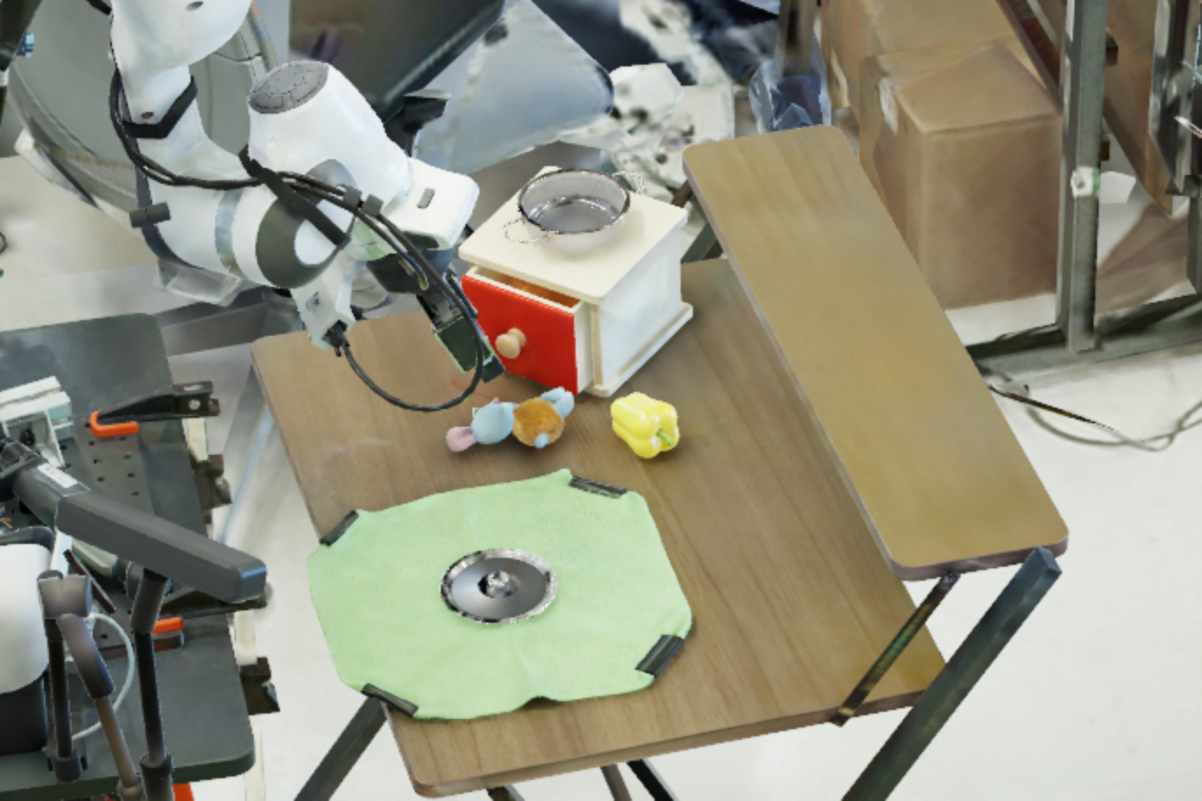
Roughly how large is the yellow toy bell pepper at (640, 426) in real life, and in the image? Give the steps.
Actual size: about 4.8 cm
Edge pixels: (626, 441), (665, 402)
Apparent size = sqrt((665 - 626)^2 + (441 - 402)^2) = 55 px
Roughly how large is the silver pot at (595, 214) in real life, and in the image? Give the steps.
Actual size: about 9.6 cm
Edge pixels: (516, 205), (624, 215)
Apparent size = sqrt((624 - 516)^2 + (215 - 205)^2) = 108 px
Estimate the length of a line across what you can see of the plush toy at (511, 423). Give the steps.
Actual size: about 10.6 cm
Edge pixels: (446, 435), (566, 414)
Apparent size = sqrt((566 - 446)^2 + (435 - 414)^2) = 122 px
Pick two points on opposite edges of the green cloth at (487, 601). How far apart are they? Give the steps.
Actual size: about 29.8 cm
Edge pixels: (323, 634), (671, 566)
Apparent size = sqrt((671 - 323)^2 + (634 - 566)^2) = 355 px
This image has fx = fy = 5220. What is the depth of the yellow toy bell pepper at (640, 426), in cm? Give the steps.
Distance from the camera = focal length * actual size / apparent size = 5220 * 4.8 / 55 = 455.6 cm
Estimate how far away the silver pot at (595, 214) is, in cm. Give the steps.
Distance from the camera = focal length * actual size / apparent size = 5220 * 9.6 / 108 = 464.0 cm
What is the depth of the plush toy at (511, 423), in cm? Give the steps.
Distance from the camera = focal length * actual size / apparent size = 5220 * 10.6 / 122 = 453.5 cm
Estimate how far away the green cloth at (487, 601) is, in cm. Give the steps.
Distance from the camera = focal length * actual size / apparent size = 5220 * 29.8 / 355 = 438.2 cm
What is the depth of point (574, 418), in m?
4.54
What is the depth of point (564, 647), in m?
4.28
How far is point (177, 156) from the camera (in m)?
4.25
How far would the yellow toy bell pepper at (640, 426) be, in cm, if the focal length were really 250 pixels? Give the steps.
Distance from the camera = focal length * actual size / apparent size = 250 * 4.8 / 55 = 21.8 cm
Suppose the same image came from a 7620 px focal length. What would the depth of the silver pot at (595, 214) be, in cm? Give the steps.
Distance from the camera = focal length * actual size / apparent size = 7620 * 9.6 / 108 = 677.3 cm
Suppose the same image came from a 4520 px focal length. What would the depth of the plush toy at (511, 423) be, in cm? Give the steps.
Distance from the camera = focal length * actual size / apparent size = 4520 * 10.6 / 122 = 392.7 cm
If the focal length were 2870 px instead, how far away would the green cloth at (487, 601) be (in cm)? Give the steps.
Distance from the camera = focal length * actual size / apparent size = 2870 * 29.8 / 355 = 240.9 cm
